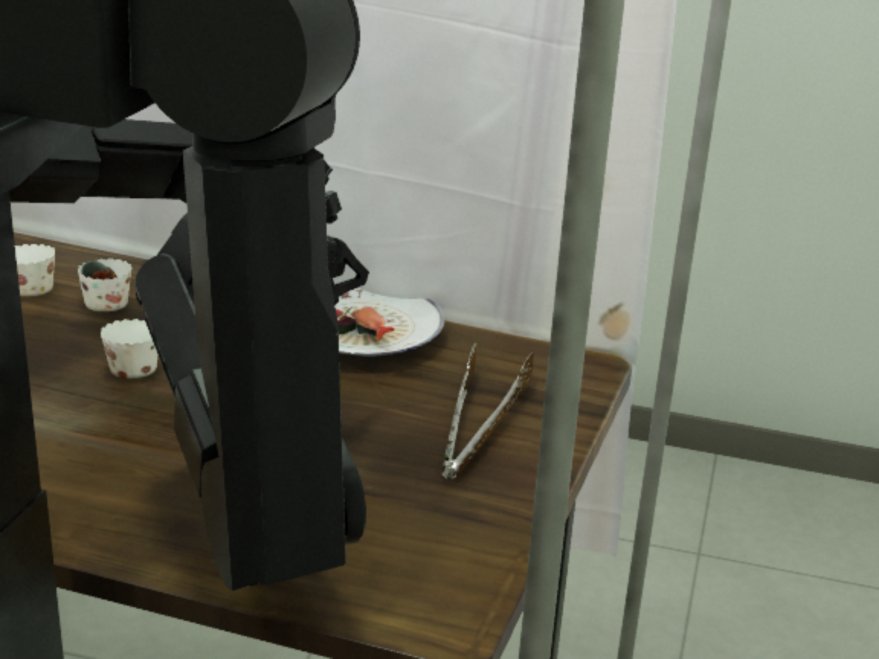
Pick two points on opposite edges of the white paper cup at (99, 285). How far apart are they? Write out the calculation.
Physical size ≈ 5.4 cm
Endpoints: (81, 285), (129, 285)
Apparent size = 129 - 81 = 48 px
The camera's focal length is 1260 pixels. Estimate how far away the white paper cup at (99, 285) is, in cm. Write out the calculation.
Depth = focal length · physical size / apparent size = 1260 · 5.4 / 48 = 141.8 cm
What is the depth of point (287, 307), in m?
0.878
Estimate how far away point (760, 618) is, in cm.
228.6
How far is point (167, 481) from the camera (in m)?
1.198
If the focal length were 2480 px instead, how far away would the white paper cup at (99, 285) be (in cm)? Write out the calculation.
Depth = focal length · physical size / apparent size = 2480 · 5.4 / 48 = 279.0 cm
